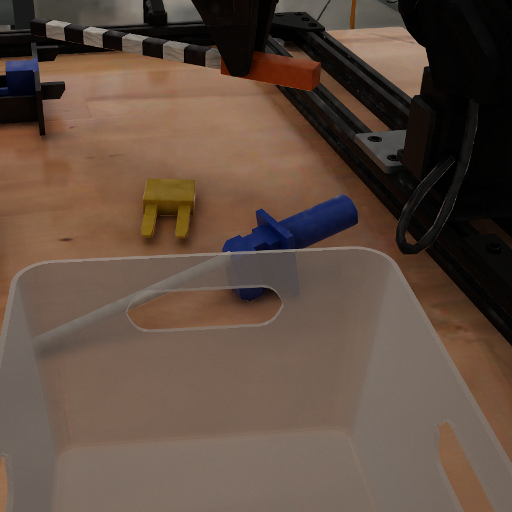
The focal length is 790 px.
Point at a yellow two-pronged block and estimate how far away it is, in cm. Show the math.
Pixel: (161, 197)
Endpoints: (142, 207), (193, 210)
Apparent span = sqrt((193 - 142)^2 + (210 - 207)^2) = 51 px
Real span: about 3.0 cm
Depth = focal length * real span / apparent span = 790 * 3.0 / 51 = 46.5 cm
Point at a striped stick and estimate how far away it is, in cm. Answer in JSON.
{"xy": [211, 57], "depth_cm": 48.5}
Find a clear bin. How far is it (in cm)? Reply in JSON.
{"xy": [318, 459], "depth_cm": 30.0}
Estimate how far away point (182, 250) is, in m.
0.434
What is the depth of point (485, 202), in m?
0.441
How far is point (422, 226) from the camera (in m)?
0.448
